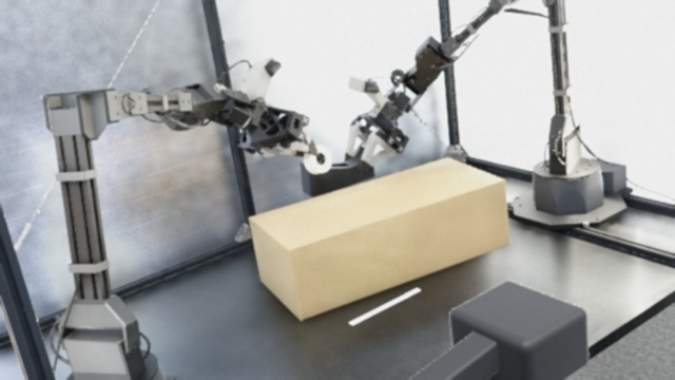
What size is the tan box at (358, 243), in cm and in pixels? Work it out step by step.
Physical size ~ 45.9 cm
Opposite edges: (259, 273), (506, 199)
Size in the image = sqrt((506 - 259)**2 + (273 - 199)**2) = 258 px
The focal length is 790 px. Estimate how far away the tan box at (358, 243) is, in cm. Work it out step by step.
Depth = focal length * physical size / size in the image = 790 * 45.9 / 258 = 140.5 cm
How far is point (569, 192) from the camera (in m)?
1.450
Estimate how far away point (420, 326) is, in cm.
122.2
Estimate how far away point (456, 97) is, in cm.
185.9
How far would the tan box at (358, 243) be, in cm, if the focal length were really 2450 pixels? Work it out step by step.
Depth = focal length * physical size / size in the image = 2450 * 45.9 / 258 = 435.9 cm
